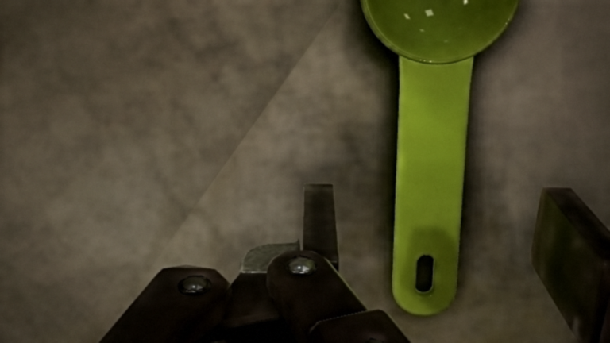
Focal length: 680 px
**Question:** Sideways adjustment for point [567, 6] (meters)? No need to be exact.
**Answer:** right: 0.04 meters

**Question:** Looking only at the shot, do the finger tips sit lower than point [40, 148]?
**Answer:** yes

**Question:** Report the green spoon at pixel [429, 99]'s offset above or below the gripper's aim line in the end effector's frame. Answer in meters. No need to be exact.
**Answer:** up: 0.02 meters

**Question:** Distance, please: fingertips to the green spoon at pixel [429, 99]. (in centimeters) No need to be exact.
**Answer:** 3 centimeters

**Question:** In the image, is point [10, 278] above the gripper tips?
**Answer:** no

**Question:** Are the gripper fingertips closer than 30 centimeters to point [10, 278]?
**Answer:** yes

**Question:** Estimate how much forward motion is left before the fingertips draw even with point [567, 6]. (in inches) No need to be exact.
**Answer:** 2 inches

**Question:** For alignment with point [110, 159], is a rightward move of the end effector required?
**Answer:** no

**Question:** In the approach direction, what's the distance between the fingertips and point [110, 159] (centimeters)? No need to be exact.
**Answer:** 4 centimeters

